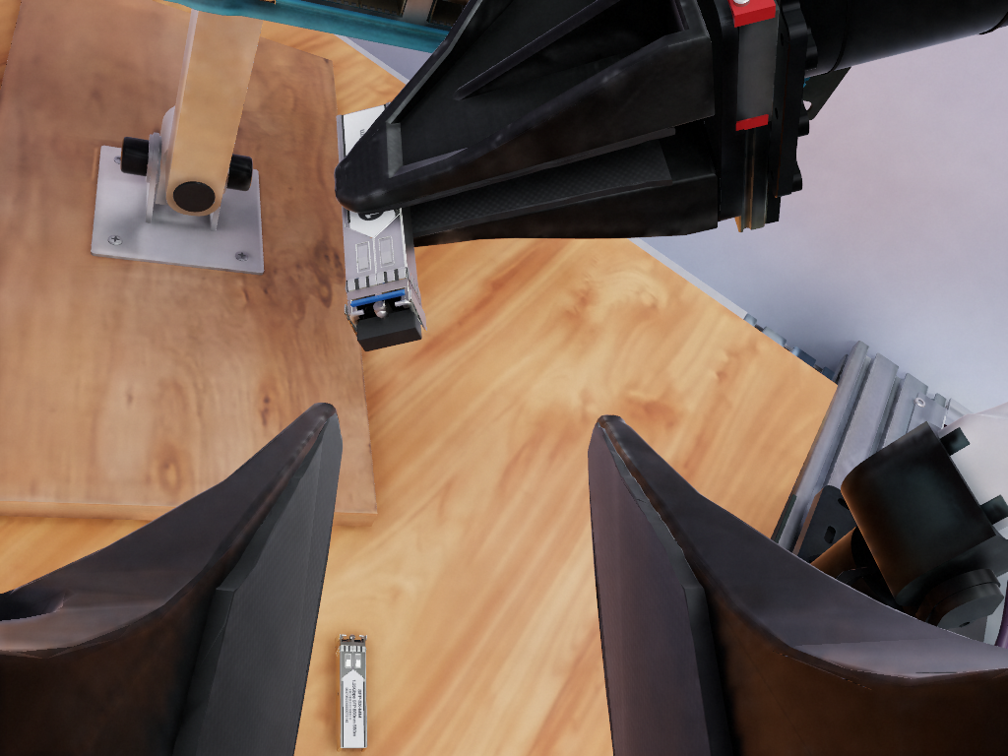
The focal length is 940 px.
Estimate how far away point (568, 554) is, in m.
0.56
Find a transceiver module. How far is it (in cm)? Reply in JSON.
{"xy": [348, 648], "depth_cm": 46.3}
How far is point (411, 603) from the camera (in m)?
0.50
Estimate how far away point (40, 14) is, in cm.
67.7
